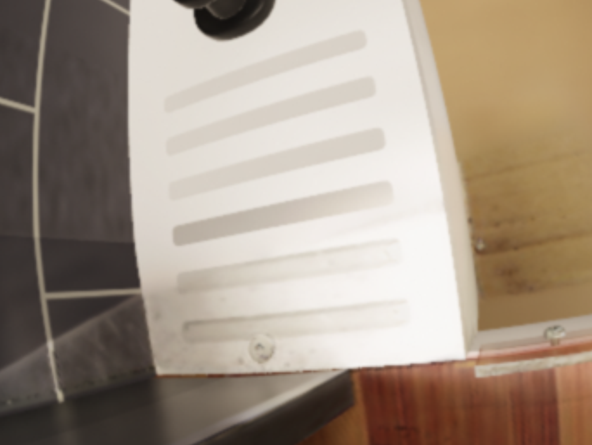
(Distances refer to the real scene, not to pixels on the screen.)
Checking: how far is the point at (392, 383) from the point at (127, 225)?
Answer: Estimated: 11.6 centimetres.
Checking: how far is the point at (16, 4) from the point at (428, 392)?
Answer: Estimated: 19.2 centimetres.
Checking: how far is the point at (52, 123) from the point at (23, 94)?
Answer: Estimated: 1.6 centimetres.
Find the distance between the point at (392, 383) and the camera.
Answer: It's about 13.5 centimetres away.
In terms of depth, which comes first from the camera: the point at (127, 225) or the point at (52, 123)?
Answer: The point at (52, 123) is nearer.
